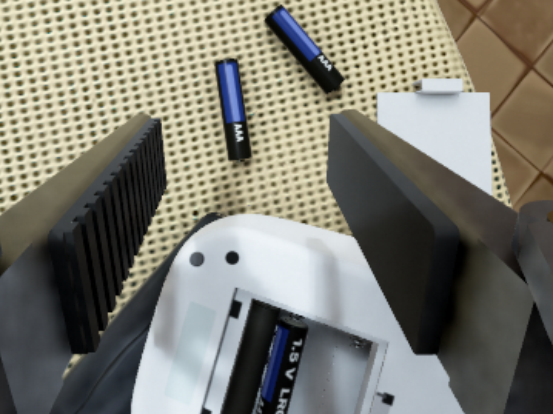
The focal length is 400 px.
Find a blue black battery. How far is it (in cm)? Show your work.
Pixel: (225, 70)
Opposite edges: (225, 58), (240, 161)
Size in pixels = √((240 − 225)² + (161 − 58)²) = 104 px
Real size ≈ 4.4 cm
Depth = focal length × real size ÷ size in pixels = 400 × 4.4 ÷ 104 = 16.9 cm
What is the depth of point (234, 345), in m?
0.141
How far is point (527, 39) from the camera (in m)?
1.072
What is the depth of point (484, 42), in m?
1.062
